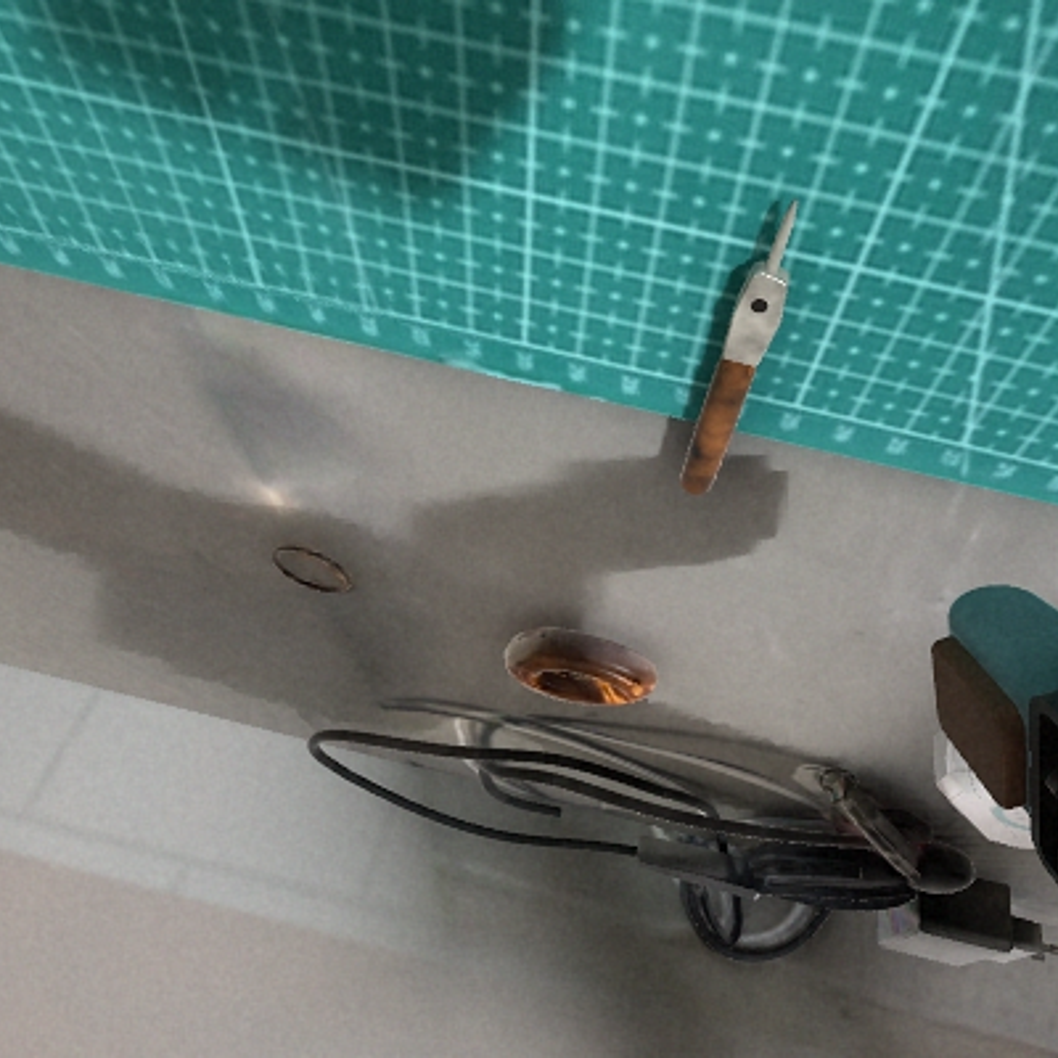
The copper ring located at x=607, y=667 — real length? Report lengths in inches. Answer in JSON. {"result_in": 1.8}
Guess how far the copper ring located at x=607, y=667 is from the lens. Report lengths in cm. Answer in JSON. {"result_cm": 23.0}
